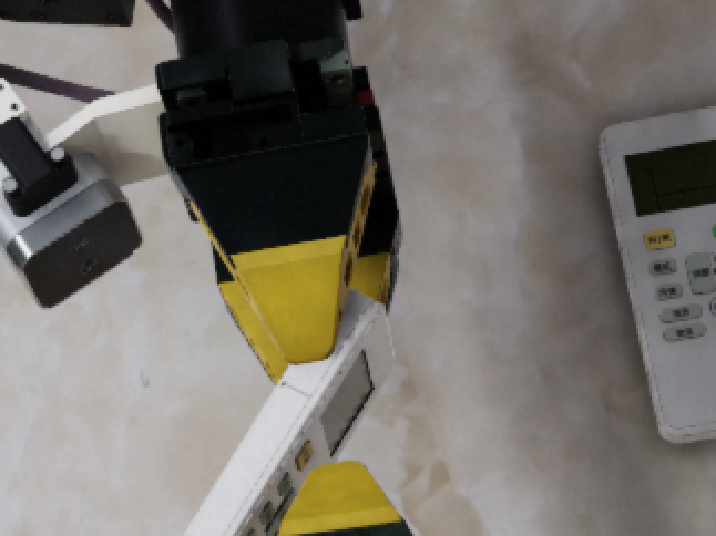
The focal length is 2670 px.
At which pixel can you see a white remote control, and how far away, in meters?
(302, 435), 0.801 meters

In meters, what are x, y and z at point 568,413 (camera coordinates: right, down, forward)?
(0.079, 0.055, 1.009)

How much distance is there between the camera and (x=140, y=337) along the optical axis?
1.04 m

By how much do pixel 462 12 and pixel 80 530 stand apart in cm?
26.1

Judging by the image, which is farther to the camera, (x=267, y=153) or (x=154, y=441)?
(x=154, y=441)

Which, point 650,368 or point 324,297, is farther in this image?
point 650,368

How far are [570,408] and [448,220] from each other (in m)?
0.09

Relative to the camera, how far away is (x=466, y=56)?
3.520ft

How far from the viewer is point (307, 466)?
82.1 centimetres

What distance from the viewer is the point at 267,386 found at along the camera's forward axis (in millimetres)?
1024

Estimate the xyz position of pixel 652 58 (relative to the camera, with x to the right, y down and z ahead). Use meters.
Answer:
(0.117, -0.083, 1.065)

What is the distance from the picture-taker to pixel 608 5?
3.531 feet

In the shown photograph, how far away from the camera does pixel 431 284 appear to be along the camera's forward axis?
1035mm

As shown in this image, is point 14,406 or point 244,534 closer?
point 244,534

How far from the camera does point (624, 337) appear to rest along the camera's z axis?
40.11 inches

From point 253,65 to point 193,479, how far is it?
23.8cm

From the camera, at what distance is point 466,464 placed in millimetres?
1004
